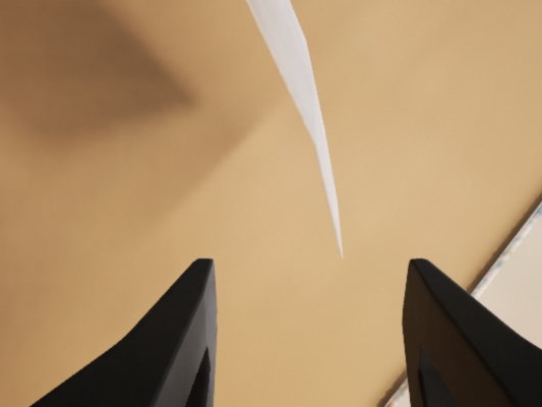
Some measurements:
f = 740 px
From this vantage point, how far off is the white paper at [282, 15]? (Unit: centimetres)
17.0 centimetres
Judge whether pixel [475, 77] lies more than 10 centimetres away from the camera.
yes
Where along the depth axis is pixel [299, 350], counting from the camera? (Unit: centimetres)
24.9 centimetres
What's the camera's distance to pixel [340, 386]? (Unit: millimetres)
249 millimetres
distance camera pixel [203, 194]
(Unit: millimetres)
254 millimetres
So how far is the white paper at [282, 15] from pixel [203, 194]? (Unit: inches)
3.8 inches
